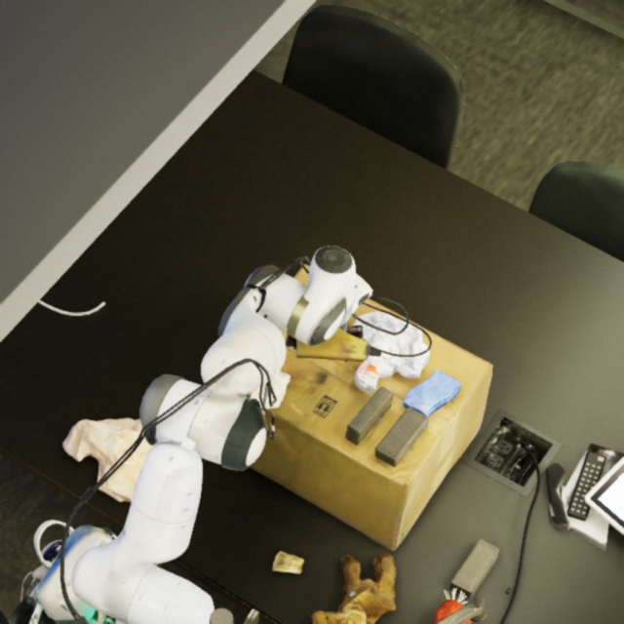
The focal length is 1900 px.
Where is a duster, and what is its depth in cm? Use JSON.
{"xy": [409, 430], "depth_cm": 375.4}
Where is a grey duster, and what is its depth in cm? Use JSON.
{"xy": [486, 559], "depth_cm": 389.6}
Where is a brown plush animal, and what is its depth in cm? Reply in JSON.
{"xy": [371, 598], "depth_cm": 380.3}
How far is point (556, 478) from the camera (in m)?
4.034
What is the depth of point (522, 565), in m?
3.899
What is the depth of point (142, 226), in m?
4.395
